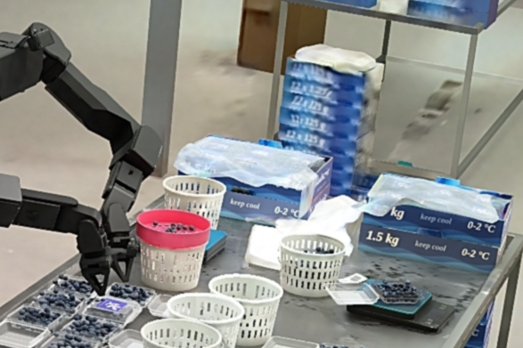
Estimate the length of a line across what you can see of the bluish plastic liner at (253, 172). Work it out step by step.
Real size ~ 40.3 cm
Edges: (179, 152), (314, 189)
Size in pixels = sqrt((314 - 179)**2 + (189 - 152)**2) = 140 px
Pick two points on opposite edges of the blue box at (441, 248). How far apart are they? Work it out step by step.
Real size ~ 41.1 cm
Edges: (358, 244), (503, 251)
Size in pixels = sqrt((503 - 358)**2 + (251 - 244)**2) = 145 px
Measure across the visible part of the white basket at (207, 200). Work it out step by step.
Real size ~ 16.2 cm
Edges: (164, 191), (220, 206)
Size in pixels = sqrt((220 - 164)**2 + (206 - 191)**2) = 58 px
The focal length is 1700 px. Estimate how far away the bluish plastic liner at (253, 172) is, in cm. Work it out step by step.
Depth = focal length * real size / size in pixels = 1700 * 40.3 / 140 = 489.4 cm
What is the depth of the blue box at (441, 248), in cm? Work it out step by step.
Depth = focal length * real size / size in pixels = 1700 * 41.1 / 145 = 481.9 cm
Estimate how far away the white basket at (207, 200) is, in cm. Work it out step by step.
Depth = focal length * real size / size in pixels = 1700 * 16.2 / 58 = 474.8 cm
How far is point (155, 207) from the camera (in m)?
4.867
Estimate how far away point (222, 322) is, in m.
3.868
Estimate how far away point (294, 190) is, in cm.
488.8
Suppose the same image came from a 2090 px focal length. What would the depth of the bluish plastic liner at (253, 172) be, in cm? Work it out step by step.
Depth = focal length * real size / size in pixels = 2090 * 40.3 / 140 = 601.6 cm
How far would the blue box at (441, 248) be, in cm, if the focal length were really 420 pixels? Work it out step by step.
Depth = focal length * real size / size in pixels = 420 * 41.1 / 145 = 119.0 cm
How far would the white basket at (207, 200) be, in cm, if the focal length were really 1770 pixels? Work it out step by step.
Depth = focal length * real size / size in pixels = 1770 * 16.2 / 58 = 494.4 cm
